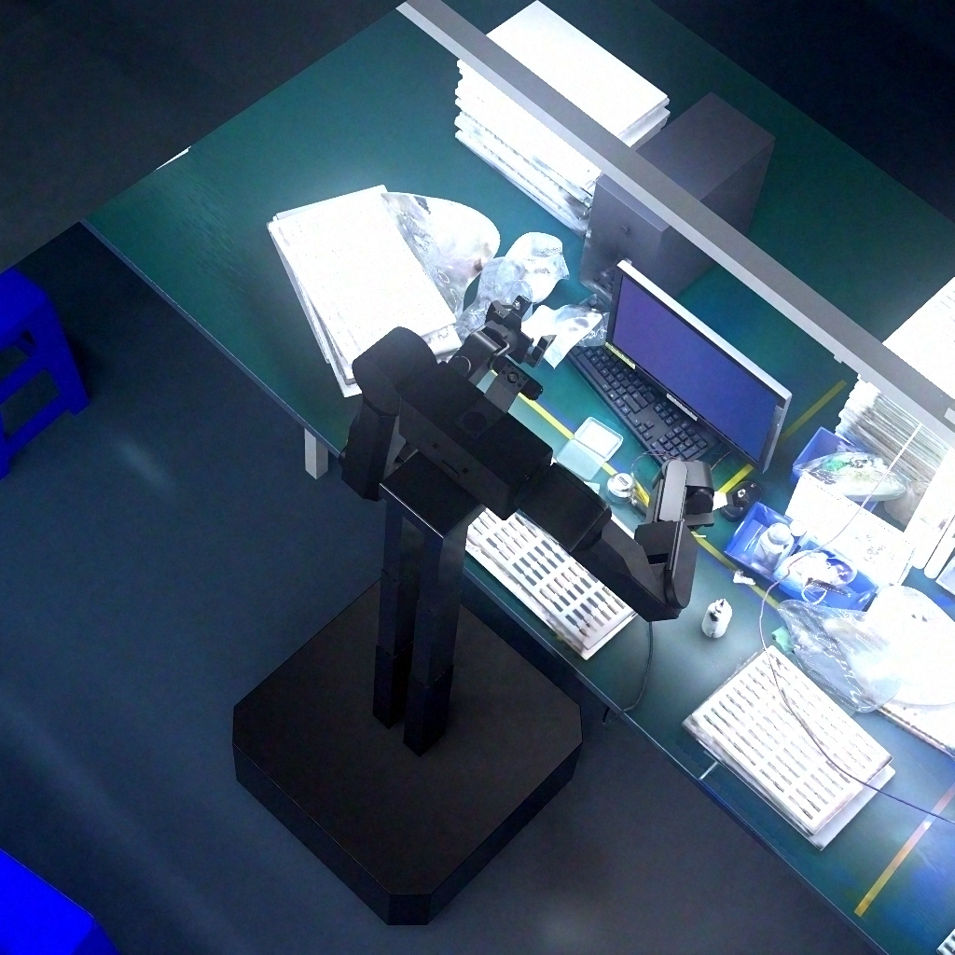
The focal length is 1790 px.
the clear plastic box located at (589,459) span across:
0.09 meters.
